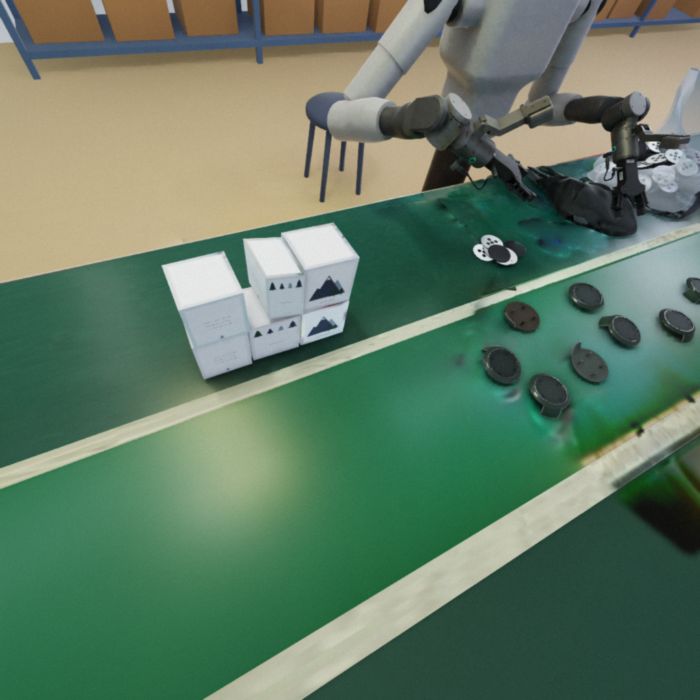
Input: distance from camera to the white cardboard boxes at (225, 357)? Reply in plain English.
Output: It's about 690 mm away.
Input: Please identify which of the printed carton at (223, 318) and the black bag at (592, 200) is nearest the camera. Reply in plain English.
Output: The printed carton, by the look of it.
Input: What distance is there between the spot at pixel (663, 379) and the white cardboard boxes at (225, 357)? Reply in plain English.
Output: It's about 980 mm.
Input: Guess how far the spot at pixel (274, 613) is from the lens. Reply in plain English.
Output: 543 mm.
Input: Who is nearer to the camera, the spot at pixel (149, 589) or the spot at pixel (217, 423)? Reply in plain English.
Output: The nearer one is the spot at pixel (149, 589).
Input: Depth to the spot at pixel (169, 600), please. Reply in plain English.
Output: Maybe 535 mm.
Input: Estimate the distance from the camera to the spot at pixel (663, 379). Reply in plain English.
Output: I'd estimate 858 mm.
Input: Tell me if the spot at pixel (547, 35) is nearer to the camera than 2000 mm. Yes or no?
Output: yes
